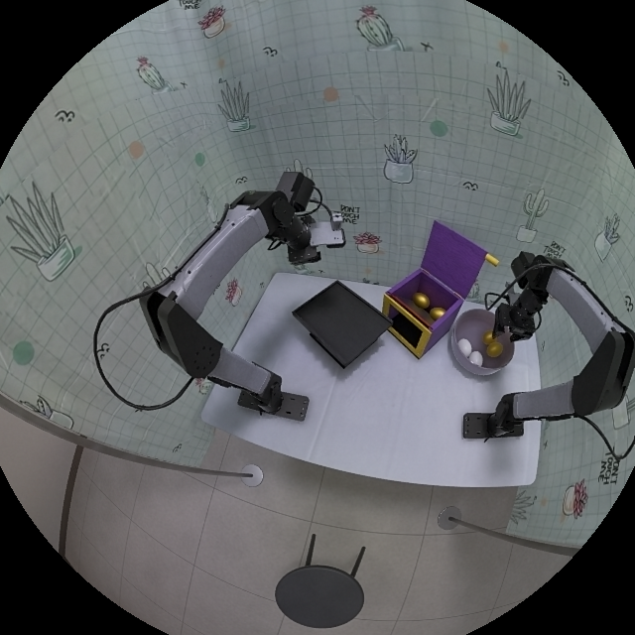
Who is nearer to the camera, pixel 169,470 or the black tray near 343,324?
the black tray near 343,324
Who is nearer to the camera, pixel 273,333 or the purple box near 457,263?
the purple box near 457,263
Who is nearer to the camera, pixel 361,428 or pixel 524,322?
pixel 524,322
Who is nearer to the camera, pixel 239,447 or pixel 292,284?
pixel 292,284
Say how far the purple box near 457,263 is from pixel 169,470. Round it.
~1.87 metres
distance camera pixel 398,352
Round it.
~0.68 metres
